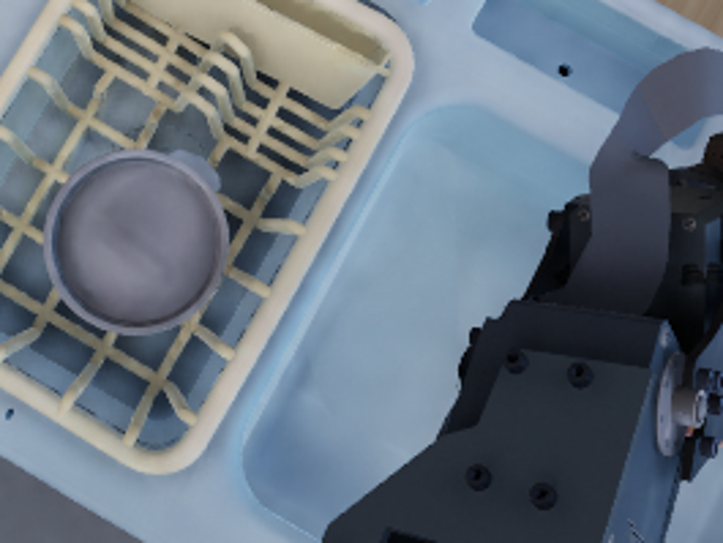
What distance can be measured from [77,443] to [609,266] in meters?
0.223

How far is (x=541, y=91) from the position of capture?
42.5cm

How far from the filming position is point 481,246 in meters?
0.477

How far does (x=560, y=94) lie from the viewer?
426 millimetres

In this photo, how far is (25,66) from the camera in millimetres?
383

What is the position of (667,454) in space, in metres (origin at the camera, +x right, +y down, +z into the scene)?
(0.056, 0.033, 0.222)

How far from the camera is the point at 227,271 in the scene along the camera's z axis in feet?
1.470

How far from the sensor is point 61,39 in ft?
1.344

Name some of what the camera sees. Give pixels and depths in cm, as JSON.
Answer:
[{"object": "yellow dish rack", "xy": [276, 23], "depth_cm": 40.5}]

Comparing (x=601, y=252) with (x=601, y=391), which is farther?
(x=601, y=252)

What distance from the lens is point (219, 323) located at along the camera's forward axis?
1.498ft

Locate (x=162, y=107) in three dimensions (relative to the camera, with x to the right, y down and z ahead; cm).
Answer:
(-7.8, -6.4, 43.1)

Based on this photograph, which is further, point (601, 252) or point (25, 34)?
point (25, 34)

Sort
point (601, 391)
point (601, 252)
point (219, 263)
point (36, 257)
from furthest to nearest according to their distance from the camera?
point (36, 257) > point (219, 263) > point (601, 252) > point (601, 391)

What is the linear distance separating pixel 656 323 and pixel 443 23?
0.743 ft

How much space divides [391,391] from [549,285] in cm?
21.5

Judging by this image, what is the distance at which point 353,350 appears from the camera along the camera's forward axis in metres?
0.467

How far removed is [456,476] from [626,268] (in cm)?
6.1
